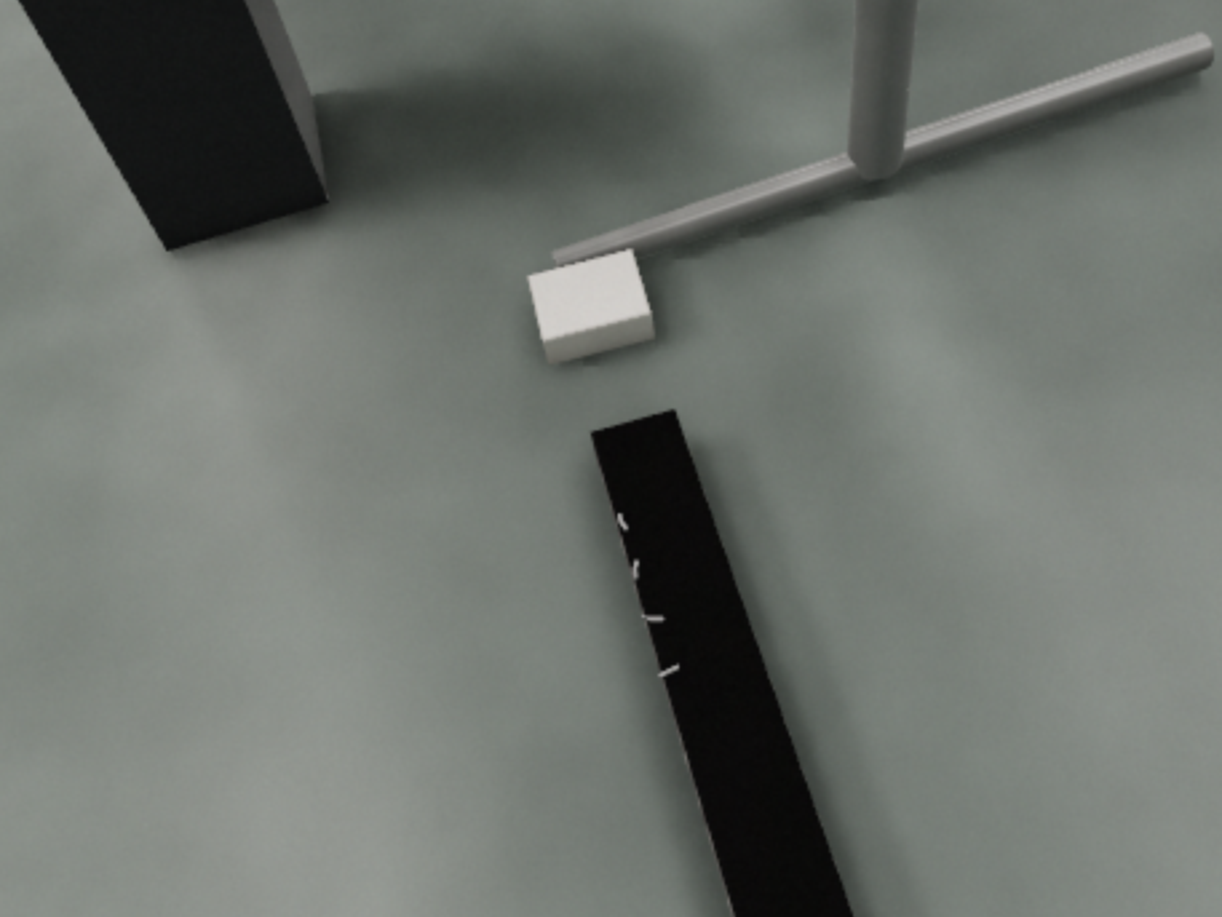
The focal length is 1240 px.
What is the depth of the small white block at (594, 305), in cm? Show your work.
True size ≈ 7.4 cm
Endpoints: (537, 320), (644, 293)
Size in the image = √((644 − 537)² + (320 − 293)²) = 110 px
Distance = focal length × true size / size in the image = 1240 × 7.4 / 110 = 83.4 cm
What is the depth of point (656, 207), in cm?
92.3
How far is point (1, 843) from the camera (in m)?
0.767
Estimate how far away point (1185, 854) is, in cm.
61.3
